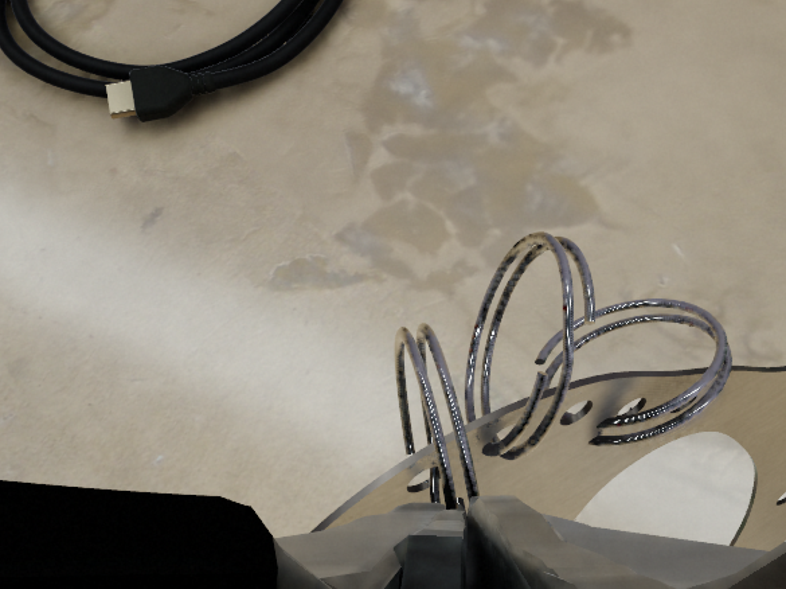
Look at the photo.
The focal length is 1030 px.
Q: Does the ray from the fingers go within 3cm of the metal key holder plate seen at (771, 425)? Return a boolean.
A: False
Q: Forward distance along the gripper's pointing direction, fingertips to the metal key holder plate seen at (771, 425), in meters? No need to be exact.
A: Around 0.05m
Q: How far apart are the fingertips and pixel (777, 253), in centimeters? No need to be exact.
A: Around 28cm
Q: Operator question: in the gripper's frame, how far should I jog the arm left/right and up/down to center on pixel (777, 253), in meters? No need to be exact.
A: Right 0.11m; down 0.12m
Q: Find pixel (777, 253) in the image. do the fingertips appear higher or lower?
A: Lower
